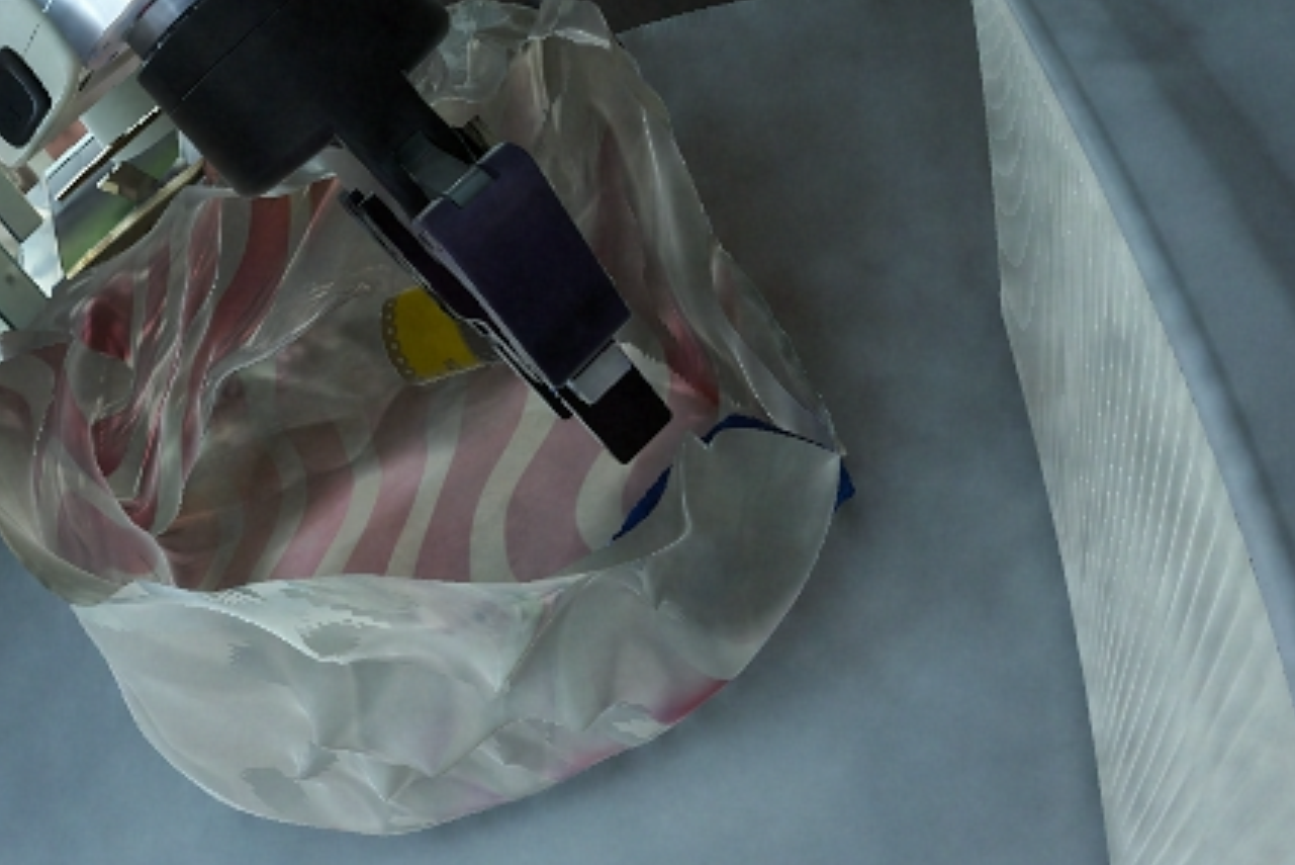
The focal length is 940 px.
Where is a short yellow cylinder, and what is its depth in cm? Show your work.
Location: (423, 341)
Endpoints: (390, 294), (446, 375)
Size in pixels = sqrt((446 - 390)^2 + (375 - 294)^2) = 98 px
True size: about 4.8 cm
Distance = focal length * true size / size in pixels = 940 * 4.8 / 98 = 46.0 cm
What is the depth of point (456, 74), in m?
0.368
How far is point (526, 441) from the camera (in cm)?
40.4
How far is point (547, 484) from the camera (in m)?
0.383
